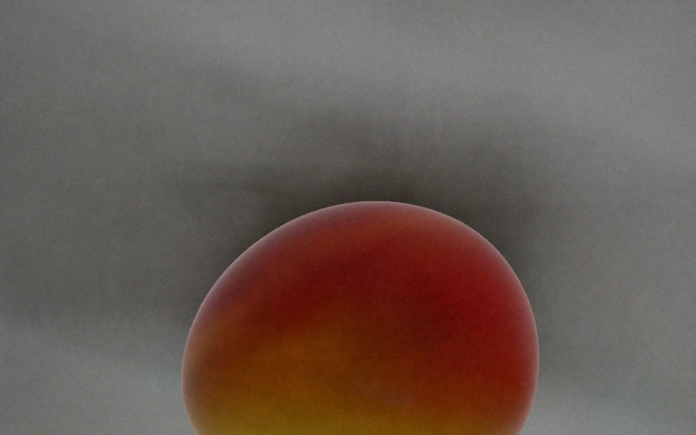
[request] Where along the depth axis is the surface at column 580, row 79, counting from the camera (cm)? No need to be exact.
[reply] about 15 cm
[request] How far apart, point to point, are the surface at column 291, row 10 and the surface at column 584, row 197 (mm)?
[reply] about 81 mm
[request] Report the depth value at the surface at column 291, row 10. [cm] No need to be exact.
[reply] about 15 cm
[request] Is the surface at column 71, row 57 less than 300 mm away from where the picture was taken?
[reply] yes
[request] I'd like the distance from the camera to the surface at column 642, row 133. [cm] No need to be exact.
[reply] about 16 cm
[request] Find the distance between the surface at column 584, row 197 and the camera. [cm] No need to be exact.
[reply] about 17 cm
